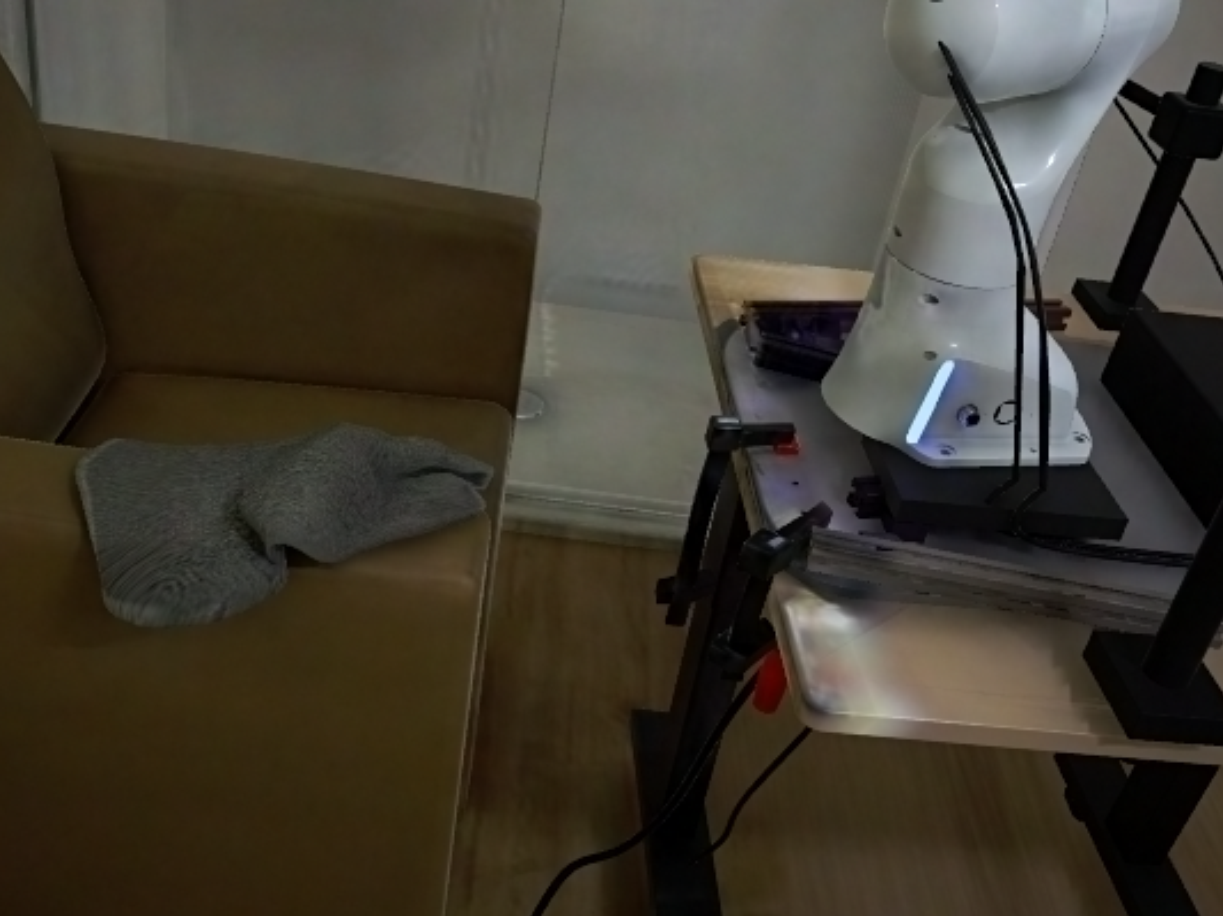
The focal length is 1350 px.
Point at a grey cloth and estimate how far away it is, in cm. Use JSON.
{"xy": [189, 549], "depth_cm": 97.4}
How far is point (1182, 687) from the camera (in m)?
0.904
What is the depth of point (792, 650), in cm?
94.6
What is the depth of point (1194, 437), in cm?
114.8
